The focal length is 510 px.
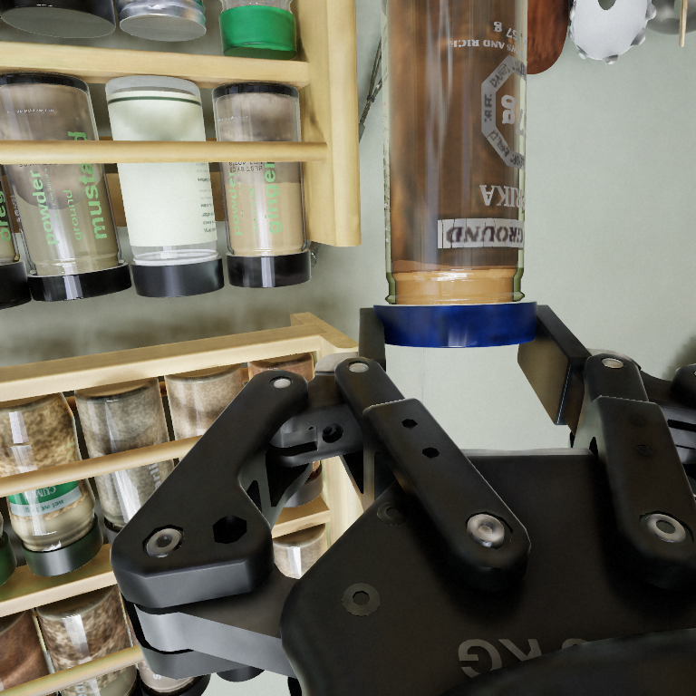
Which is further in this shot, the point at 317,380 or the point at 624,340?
the point at 624,340

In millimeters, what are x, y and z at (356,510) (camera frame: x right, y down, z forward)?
(6, 108, 335)

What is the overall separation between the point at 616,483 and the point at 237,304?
315 mm

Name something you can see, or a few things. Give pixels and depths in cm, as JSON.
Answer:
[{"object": "wooden spice shelf", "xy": [42, 381], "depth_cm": 27.0}, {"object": "kitchen utensil", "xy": [603, 31], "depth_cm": 39.1}]

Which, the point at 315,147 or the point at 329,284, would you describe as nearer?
the point at 315,147

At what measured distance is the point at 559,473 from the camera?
0.092 m

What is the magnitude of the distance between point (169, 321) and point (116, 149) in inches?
5.48

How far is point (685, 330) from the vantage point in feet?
1.907

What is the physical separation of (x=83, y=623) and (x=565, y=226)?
485 mm

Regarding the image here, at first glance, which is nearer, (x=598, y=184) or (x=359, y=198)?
(x=359, y=198)

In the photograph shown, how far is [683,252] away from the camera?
1.785 ft

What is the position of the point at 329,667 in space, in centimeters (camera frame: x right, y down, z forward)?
(-0.2, 3.9, 6.2)

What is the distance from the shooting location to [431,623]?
67mm

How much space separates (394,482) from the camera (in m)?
0.093

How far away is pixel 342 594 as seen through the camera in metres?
0.071

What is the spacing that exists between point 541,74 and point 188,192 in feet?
1.042

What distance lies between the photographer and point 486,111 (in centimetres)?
13.4

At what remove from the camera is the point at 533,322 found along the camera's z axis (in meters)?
0.147
